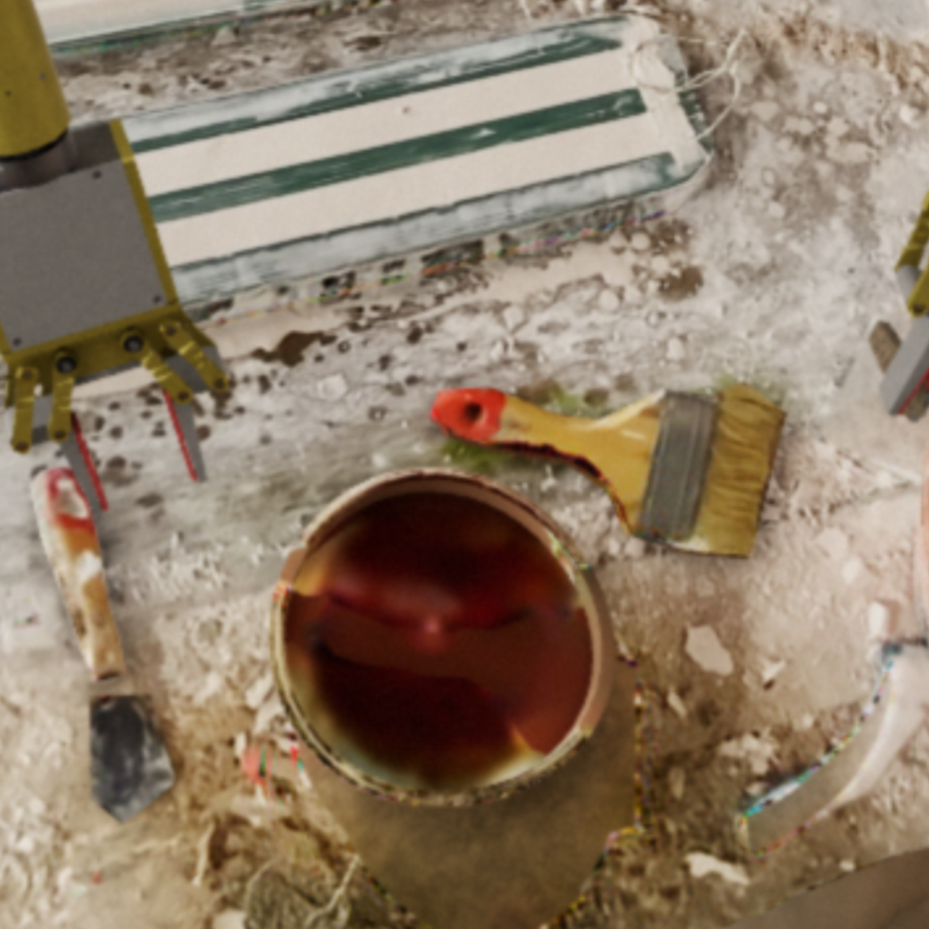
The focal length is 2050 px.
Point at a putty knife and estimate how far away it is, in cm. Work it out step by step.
Pixel: (80, 544)
Edges: (51, 467), (104, 679)
Span in pixels = √((104 - 51)² + (679 - 467)²) = 219 px
Actual span ≈ 12.3 cm
Depth = focal length × actual span / span in pixels = 2050 × 12.3 / 219 = 115.1 cm
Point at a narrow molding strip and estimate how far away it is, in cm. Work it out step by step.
Pixel: (261, 182)
Edges: (400, 55), (445, 269)
Span in pixels = √((445 - 400)² + (269 - 55)²) = 219 px
Actual span ≈ 14.0 cm
Depth = focal length × actual span / span in pixels = 2050 × 14.0 / 219 = 131.1 cm
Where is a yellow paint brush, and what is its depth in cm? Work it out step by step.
Pixel: (709, 492)
Edges: (438, 398), (768, 480)
Span in pixels = √((768 - 438)² + (480 - 398)²) = 340 px
Actual span ≈ 20.4 cm
Depth = focal length × actual span / span in pixels = 2050 × 20.4 / 340 = 123.0 cm
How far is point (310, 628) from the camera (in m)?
1.152
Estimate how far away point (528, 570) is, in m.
1.194
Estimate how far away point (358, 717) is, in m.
1.145
